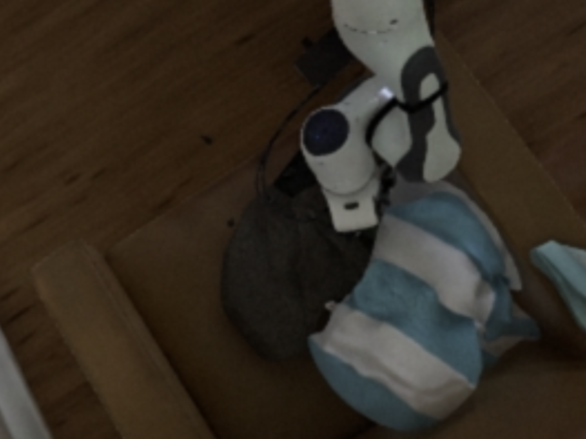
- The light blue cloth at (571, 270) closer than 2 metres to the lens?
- yes
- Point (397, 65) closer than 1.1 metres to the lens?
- no
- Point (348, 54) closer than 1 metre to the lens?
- no
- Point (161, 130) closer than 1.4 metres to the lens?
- no
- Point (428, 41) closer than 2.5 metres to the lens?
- yes
